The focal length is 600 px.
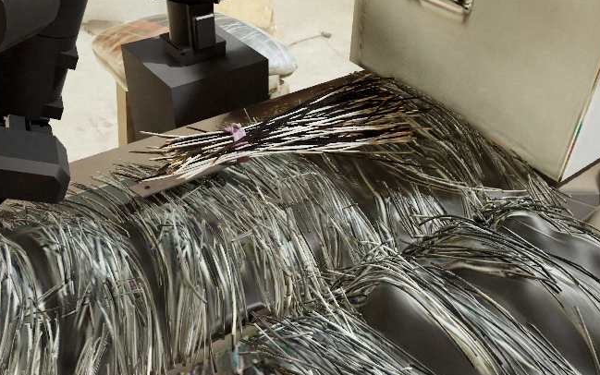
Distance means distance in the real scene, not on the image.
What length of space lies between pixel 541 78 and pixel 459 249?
0.20m

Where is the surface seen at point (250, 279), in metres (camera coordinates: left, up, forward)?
(0.037, -0.068, 0.444)

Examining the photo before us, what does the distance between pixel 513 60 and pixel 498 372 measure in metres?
0.30

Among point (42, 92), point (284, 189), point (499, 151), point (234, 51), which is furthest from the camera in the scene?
point (234, 51)

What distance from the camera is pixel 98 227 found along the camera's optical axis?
1.554ft

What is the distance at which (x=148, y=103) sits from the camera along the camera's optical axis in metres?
0.79

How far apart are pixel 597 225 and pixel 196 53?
49.7cm

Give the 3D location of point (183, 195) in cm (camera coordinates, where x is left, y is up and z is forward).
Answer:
(10.1, -0.7, 51.8)

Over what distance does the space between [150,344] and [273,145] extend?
20.3 cm

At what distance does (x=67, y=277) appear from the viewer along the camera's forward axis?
1.429ft

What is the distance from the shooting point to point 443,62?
2.041 ft

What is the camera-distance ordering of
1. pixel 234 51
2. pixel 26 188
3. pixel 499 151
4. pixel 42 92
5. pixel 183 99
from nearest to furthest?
pixel 26 188, pixel 42 92, pixel 499 151, pixel 183 99, pixel 234 51

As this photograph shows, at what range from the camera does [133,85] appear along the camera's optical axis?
0.81 m

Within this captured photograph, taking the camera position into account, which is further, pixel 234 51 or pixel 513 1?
pixel 234 51

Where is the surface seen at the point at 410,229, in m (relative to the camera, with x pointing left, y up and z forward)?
(-0.092, -0.035, 0.499)

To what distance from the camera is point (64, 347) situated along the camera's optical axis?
1.306ft

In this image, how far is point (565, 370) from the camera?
1.258ft

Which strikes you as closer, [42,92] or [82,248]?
[42,92]

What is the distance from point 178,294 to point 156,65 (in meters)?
0.41

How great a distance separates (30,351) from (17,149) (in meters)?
0.13

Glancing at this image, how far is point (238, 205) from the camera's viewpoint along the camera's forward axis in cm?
51.1

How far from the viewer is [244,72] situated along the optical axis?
2.501 feet

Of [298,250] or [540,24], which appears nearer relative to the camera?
[298,250]
